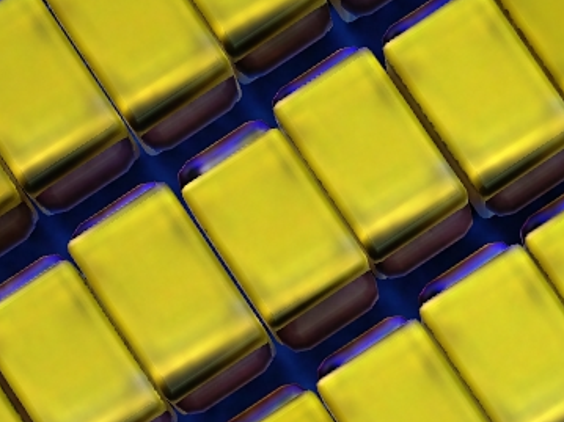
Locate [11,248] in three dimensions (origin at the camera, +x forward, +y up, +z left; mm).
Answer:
(562, -6, 41)

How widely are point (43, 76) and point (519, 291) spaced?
78 millimetres

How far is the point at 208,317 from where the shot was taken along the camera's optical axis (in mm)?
545

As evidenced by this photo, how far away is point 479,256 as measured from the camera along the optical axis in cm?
55.0

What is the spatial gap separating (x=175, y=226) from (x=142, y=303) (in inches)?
0.49

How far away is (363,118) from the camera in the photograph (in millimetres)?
548

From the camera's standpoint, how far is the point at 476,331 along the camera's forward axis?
1.780ft

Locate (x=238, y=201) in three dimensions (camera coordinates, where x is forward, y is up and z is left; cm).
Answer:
(54.8, 0.1, 0.7)

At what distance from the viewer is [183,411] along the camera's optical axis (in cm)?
56.5

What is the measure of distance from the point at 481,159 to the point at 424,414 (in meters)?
0.04

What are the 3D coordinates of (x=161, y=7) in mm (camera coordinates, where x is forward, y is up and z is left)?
(553, 31, 18)

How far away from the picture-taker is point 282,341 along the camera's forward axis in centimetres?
55.3

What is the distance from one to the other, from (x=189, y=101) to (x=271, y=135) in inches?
0.58

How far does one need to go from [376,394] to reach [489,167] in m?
0.04

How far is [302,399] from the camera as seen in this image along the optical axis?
0.54m

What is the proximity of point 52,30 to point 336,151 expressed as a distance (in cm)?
4.7

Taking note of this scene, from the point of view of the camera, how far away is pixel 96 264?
0.55 meters

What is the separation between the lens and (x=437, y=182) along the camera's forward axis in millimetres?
546
